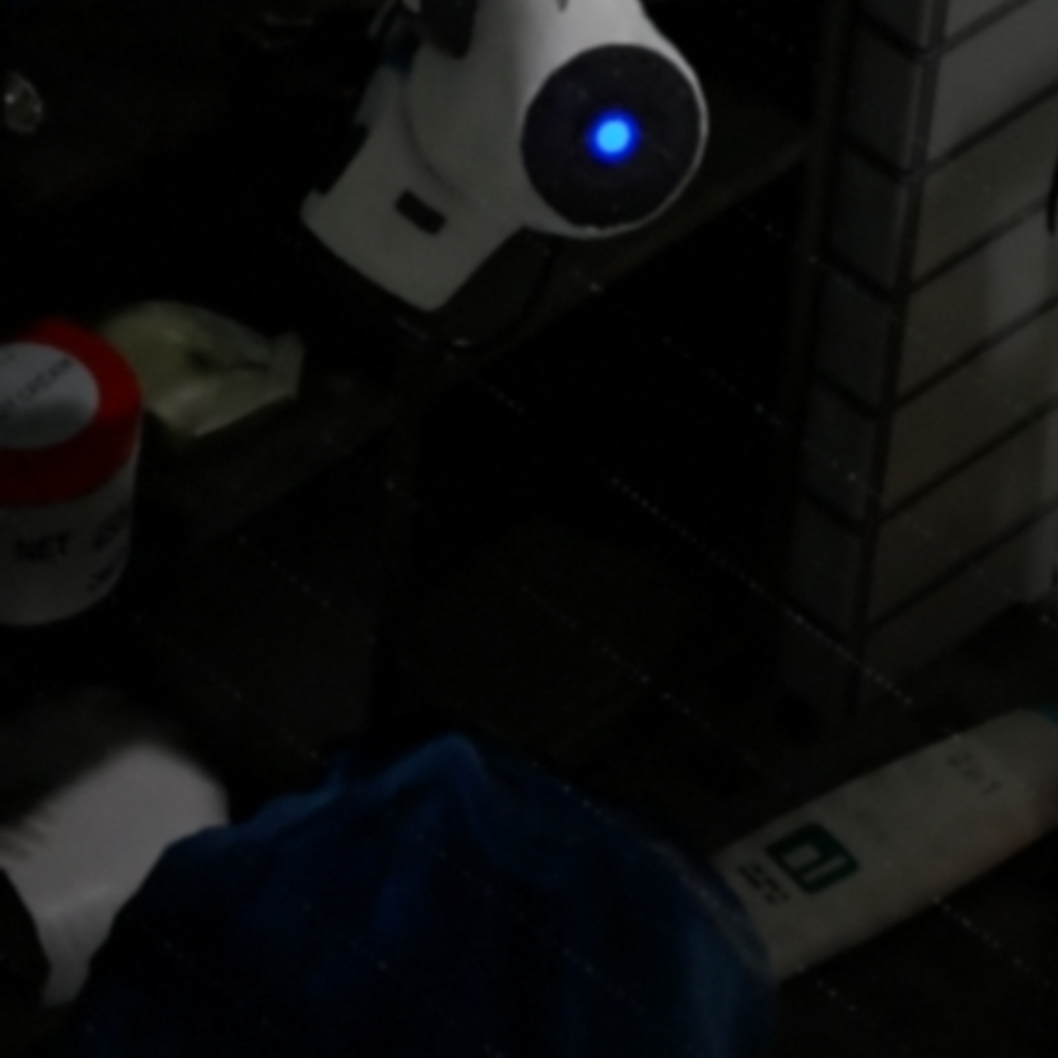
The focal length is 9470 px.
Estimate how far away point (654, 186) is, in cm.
343.1
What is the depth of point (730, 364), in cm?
430.2
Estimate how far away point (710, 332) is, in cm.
430.1
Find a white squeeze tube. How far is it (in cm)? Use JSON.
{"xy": [973, 803], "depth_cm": 434.8}
